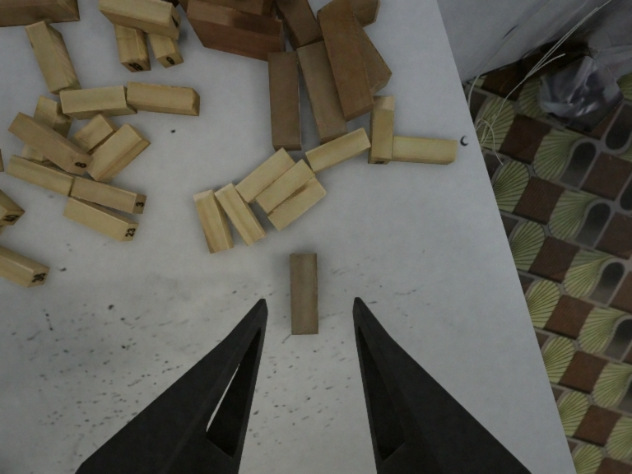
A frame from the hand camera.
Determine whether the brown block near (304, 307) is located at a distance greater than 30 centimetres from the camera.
No.
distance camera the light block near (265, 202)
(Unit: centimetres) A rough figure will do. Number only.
15
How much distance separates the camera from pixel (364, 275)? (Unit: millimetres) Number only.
162
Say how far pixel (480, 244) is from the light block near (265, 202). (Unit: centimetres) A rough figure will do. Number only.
19
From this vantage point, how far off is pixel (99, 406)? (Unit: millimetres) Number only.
167
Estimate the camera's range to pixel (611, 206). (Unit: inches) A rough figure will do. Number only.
27
